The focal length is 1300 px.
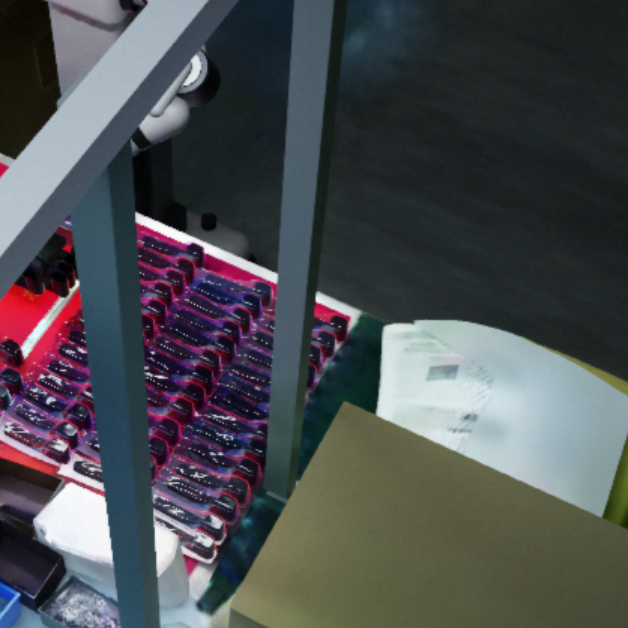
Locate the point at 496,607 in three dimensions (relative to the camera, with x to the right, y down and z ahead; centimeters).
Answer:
(23.3, 37.6, 166.6)

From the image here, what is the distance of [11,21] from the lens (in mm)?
3273

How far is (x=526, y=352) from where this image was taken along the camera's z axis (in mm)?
2245

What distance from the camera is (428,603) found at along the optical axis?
5.456 ft

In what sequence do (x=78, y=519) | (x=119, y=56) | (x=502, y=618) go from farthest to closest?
(x=78, y=519), (x=502, y=618), (x=119, y=56)

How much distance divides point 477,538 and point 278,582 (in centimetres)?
27.0

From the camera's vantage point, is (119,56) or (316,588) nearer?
(119,56)

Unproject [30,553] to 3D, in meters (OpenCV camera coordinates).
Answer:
(-0.472, 0.400, 2.133)

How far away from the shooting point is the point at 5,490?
2.197m

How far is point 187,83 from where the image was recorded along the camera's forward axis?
7.011ft

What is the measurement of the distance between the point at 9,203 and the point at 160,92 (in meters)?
0.177

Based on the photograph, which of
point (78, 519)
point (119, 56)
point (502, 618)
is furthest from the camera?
point (78, 519)

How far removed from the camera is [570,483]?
209.0cm

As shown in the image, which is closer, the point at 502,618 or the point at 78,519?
the point at 502,618

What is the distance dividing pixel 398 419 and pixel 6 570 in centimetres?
69.5

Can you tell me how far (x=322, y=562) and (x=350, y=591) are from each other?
0.174 ft

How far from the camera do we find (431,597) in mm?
1668

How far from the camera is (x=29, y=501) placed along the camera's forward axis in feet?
7.180

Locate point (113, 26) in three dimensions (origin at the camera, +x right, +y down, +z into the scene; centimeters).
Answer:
(-37.4, -53.6, 242.4)

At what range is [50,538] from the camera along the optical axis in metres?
2.067

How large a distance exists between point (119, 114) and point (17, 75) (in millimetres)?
2547

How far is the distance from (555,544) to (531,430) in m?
0.413
